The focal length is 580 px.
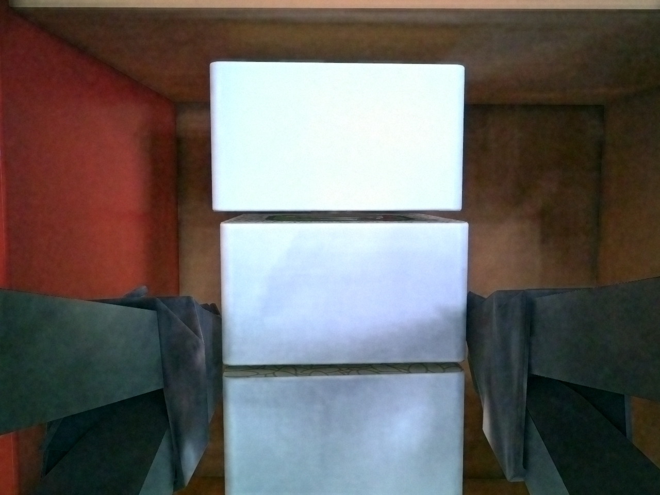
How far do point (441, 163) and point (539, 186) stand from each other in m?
0.082

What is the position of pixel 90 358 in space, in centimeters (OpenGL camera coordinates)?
(-2.1, -1.0, -5.1)

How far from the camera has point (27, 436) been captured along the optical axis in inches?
3.21

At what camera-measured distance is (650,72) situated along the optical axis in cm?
11.4

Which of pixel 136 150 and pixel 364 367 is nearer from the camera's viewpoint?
pixel 364 367

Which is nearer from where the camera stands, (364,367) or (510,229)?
(364,367)

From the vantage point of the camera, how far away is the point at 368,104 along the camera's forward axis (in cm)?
8.4

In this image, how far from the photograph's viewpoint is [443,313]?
0.087 metres

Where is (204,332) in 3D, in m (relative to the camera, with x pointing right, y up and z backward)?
(-0.019, -0.013, -0.088)

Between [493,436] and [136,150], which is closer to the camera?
[493,436]

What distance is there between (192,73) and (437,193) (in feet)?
0.198

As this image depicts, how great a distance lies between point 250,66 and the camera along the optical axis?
0.270 ft

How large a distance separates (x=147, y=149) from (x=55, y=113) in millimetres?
43

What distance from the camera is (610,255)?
0.492 ft

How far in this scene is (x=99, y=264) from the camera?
0.347 feet

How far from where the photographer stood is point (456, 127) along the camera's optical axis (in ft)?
0.278

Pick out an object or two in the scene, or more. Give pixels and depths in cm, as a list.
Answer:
- white block (275, 282): 8.5 cm

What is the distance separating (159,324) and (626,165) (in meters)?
0.122
